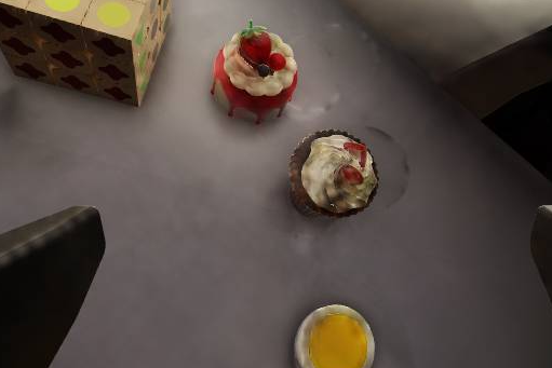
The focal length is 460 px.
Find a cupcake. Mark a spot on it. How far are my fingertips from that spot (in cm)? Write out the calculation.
Where the fingertips would meet: pixel (317, 230), depth: about 9.2 cm
Cupcake: pixel (349, 188), depth: about 30.8 cm
Ahead = object depth - fingertip depth = 30.8 - 9.2 = 21.6 cm
Right of the fingertips: about 1.9 cm
Down from the fingertips: about 0.8 cm
Total distance = sqrt(ahead^2 + right^2 + down^2) = sqrt(21.6^2 + 1.9^2 + 0.8^2) = 21.7 cm
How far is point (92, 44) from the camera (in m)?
0.282
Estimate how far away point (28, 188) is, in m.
0.306
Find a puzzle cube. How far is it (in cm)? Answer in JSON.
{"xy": [90, 7], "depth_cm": 27.3}
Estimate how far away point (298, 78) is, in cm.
40.6
